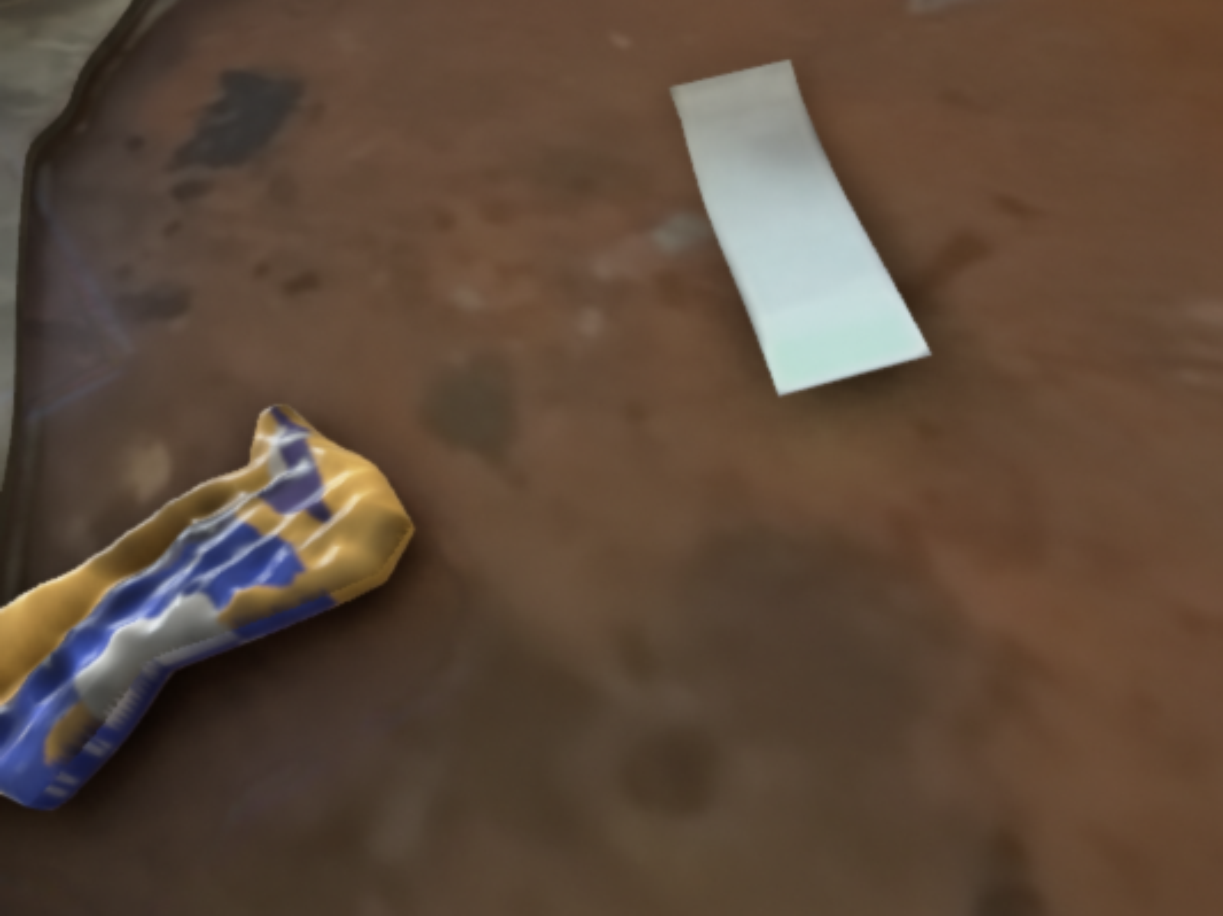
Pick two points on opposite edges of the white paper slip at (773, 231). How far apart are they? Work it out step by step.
Real size ~ 2.3 cm
Endpoints: (722, 251), (848, 202)
Size in pixels = sqrt((848 - 722)**2 + (251 - 202)**2) = 135 px
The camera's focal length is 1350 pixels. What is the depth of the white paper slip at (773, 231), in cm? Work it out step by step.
Depth = focal length * real size / size in pixels = 1350 * 2.3 / 135 = 23.0 cm
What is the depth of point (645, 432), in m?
0.214
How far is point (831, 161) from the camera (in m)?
0.238
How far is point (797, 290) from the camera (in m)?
0.214
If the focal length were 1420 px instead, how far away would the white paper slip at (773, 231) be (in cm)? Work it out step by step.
Depth = focal length * real size / size in pixels = 1420 * 2.3 / 135 = 24.2 cm
